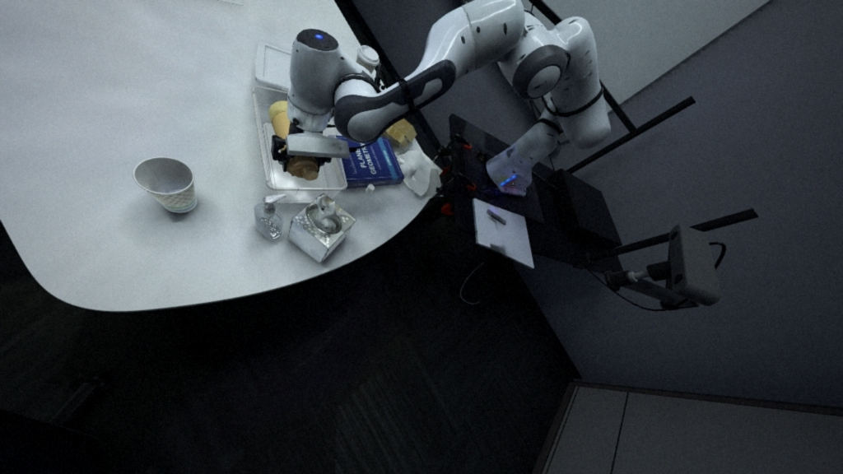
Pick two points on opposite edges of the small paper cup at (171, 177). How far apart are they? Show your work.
Physical span ≈ 9.1 cm
Edges: (155, 198), (184, 163)
Apparent span = √((184 - 155)² + (198 - 163)²) = 45 px
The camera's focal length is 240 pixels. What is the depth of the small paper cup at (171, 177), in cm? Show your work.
Depth = focal length · physical span / apparent span = 240 · 9.1 / 45 = 48.5 cm
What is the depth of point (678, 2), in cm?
104.8
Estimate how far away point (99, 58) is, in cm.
60.9
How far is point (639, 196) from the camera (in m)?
1.381
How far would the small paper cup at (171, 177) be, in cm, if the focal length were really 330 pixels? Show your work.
Depth = focal length · physical span / apparent span = 330 · 9.1 / 45 = 66.7 cm
